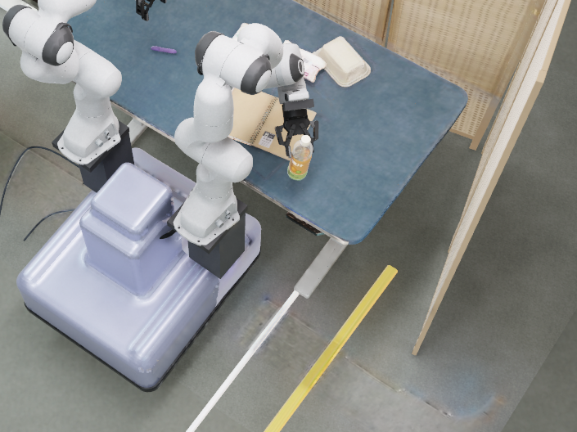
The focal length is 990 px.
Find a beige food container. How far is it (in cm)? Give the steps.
Pixel: (337, 63)
Edge pixels: (325, 44), (358, 80)
Apparent span = √((358 − 325)² + (80 − 44)²) = 49 px
Physical span ≈ 17.0 cm
Depth = focal length × physical span / apparent span = 990 × 17.0 / 49 = 343.5 cm
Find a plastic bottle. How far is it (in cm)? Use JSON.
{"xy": [305, 154], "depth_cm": 302.7}
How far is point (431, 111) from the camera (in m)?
3.324
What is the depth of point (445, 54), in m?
3.705
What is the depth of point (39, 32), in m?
2.684
